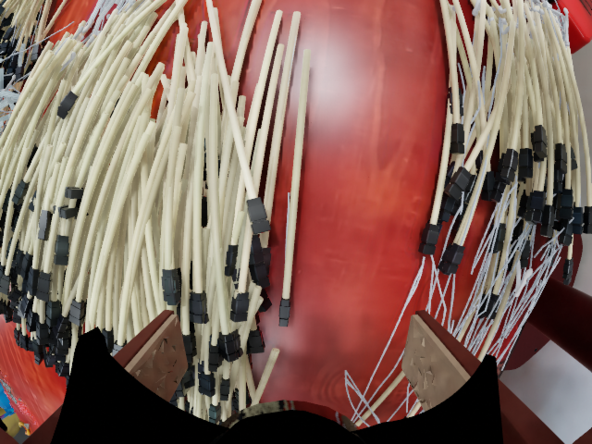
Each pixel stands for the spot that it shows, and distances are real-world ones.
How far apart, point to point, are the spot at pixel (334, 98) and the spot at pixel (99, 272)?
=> Looks like 202 mm.
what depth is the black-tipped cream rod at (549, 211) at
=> 128 mm.
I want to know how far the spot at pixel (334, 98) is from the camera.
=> Its depth is about 181 mm.
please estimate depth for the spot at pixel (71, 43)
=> It's 131 mm away.
